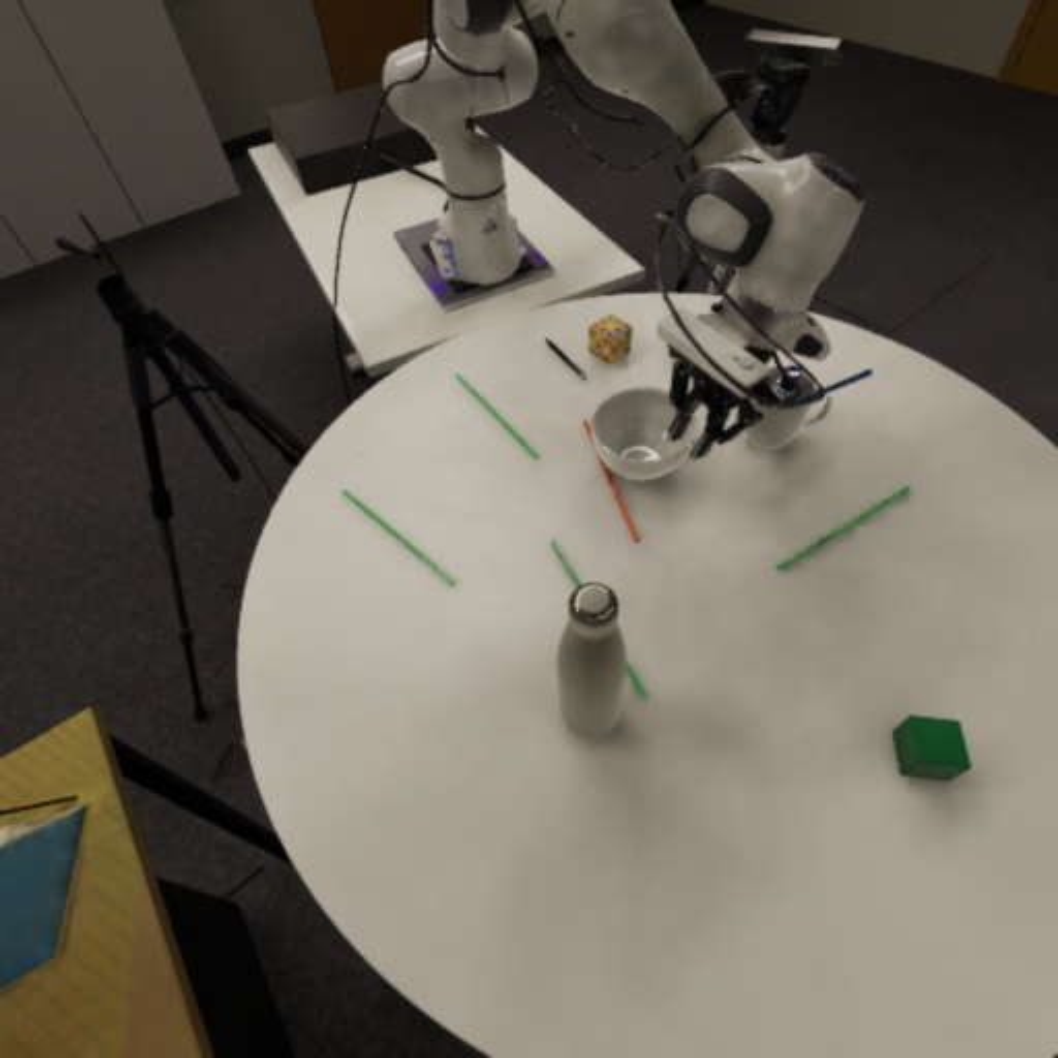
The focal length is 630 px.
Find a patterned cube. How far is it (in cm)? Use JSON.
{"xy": [606, 339], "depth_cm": 107.8}
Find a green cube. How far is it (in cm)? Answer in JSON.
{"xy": [932, 738], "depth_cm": 64.8}
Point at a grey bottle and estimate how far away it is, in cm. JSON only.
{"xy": [577, 666], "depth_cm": 58.4}
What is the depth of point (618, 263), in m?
1.315
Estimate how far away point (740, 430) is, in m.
0.776
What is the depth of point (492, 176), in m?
1.127
